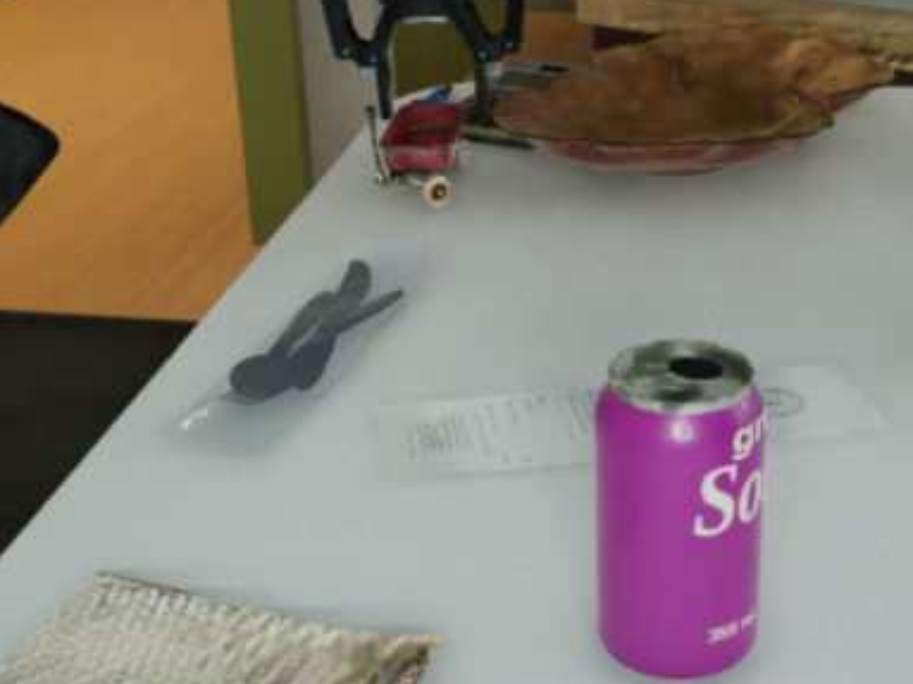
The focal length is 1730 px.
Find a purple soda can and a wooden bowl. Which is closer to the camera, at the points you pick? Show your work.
Purple soda can: pixel (675, 592), depth ≈ 65.1 cm
Wooden bowl: pixel (675, 94), depth ≈ 131.4 cm
Depths: 65.1 < 131.4
Closer: purple soda can
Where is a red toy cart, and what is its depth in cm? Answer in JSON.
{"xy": [439, 137], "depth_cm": 123.3}
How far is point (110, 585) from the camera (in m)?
0.718
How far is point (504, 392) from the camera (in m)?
0.914
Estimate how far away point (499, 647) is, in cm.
70.3
